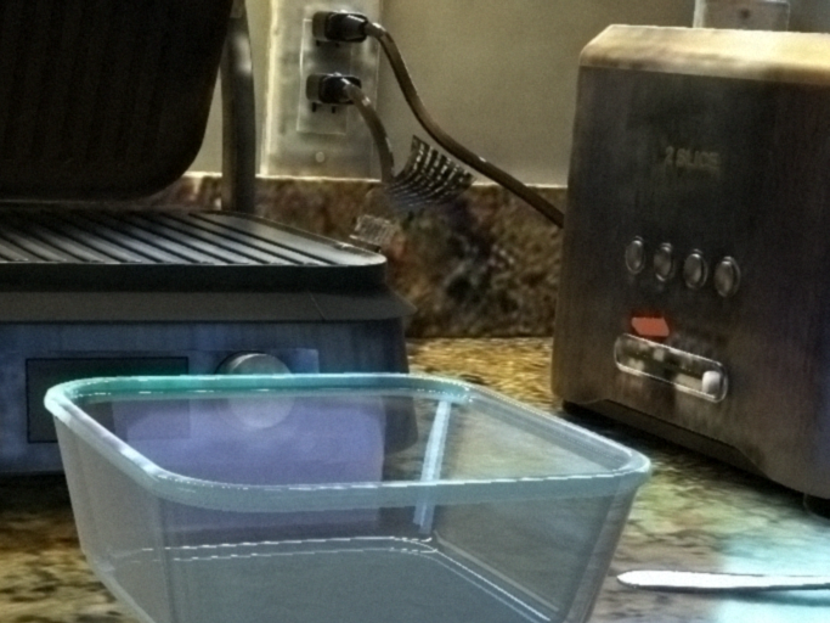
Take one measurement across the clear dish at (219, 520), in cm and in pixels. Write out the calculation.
Physical size ≈ 17.5 cm
Edges: (76, 529), (626, 521)
Apparent size = √((626 − 76)² + (529 − 521)²) = 550 px
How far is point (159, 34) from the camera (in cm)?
96.2
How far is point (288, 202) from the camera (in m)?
1.113
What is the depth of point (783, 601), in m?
0.650
